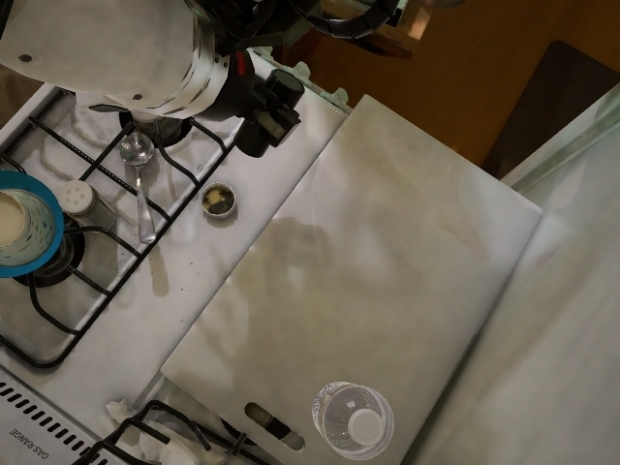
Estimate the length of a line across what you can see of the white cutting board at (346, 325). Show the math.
True span: about 44.0 cm
Opposite edges: (258, 445), (469, 160)
Span in pixels = sqrt((469 - 258)^2 + (445 - 160)^2) = 355 px
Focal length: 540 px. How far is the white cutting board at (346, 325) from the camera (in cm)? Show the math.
Depth = focal length * true span / span in pixels = 540 * 44.0 / 355 = 66.9 cm
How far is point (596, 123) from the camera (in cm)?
69.9
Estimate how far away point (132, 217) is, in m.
0.708
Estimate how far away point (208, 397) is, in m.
0.624
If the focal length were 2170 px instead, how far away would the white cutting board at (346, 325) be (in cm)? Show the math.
Depth = focal length * true span / span in pixels = 2170 * 44.0 / 355 = 269.0 cm
